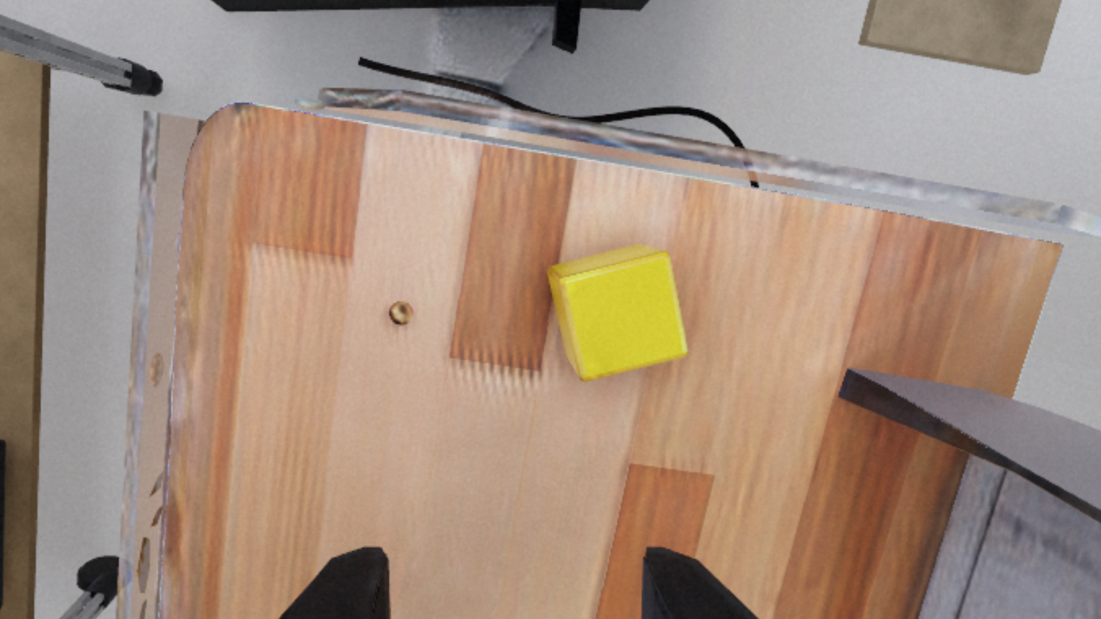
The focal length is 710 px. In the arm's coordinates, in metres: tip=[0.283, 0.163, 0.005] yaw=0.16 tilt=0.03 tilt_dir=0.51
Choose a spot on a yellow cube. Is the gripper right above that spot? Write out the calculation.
Yellow cube: at (632, 324)
Spot straight below the gripper: (497, 462)
Error right in the image ≈ 0.033 m
Error up in the image ≈ 0.049 m
Image right, in the arm's axes = (cos(yaw), sin(yaw)) = (cos(0.16), sin(0.16)) = (0.987, 0.159)
Image up, in the arm's axes = (-sin(yaw), cos(yaw)) = (-0.159, 0.987)
Move = error right × image right + error up × image up = 0.033 × (0.987, 0.159) + 0.049 × (-0.159, 0.987) = (0.025, 0.054) m
New position = tip + move = (0.283, 0.163) + (0.025, 0.054) = (0.308, 0.217) m
Length of the move = √(0.025² + 0.054²) = 0.060 m
Lined up (within 0.02 m)? 0.060 ≥ 0.02, so no
